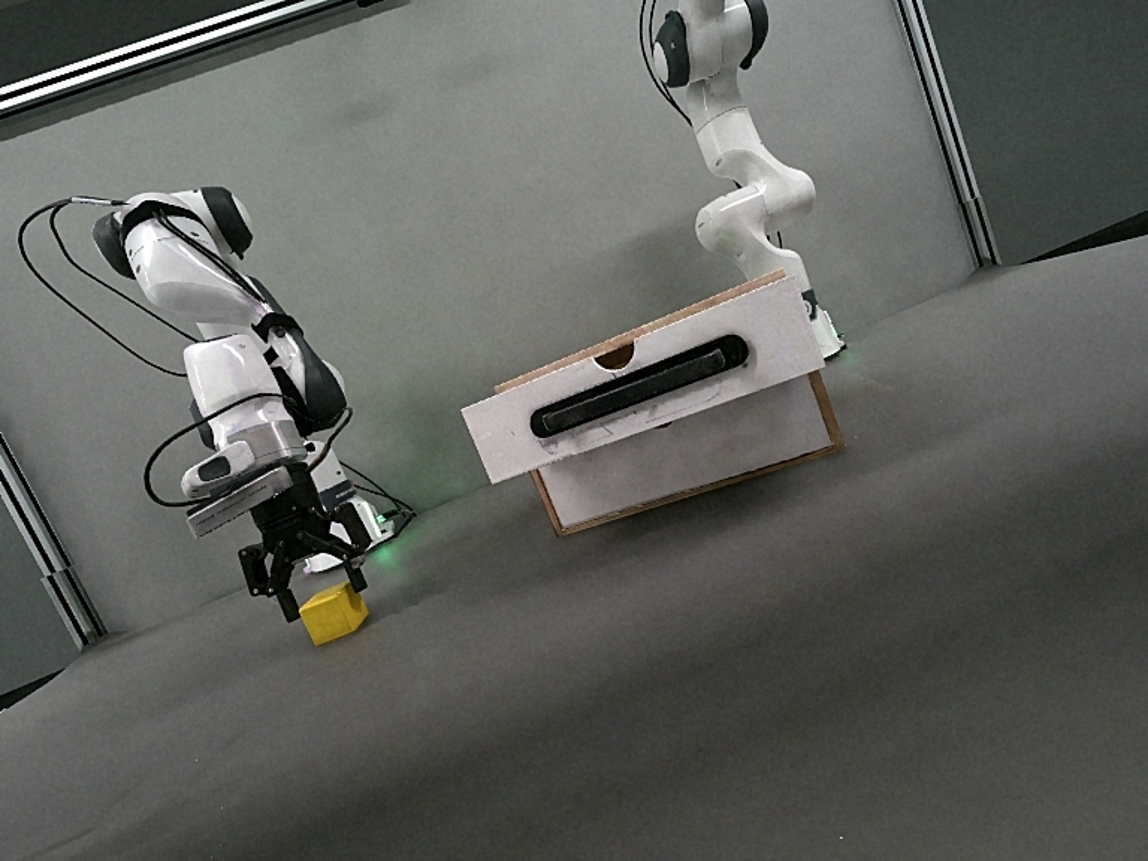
The wooden cabinet @ [734, 423] width in m? Format: JSON
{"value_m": 0.202}
What's the camera's distance to the wooden cabinet @ [734, 423] in m? Format: JSON
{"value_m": 0.594}
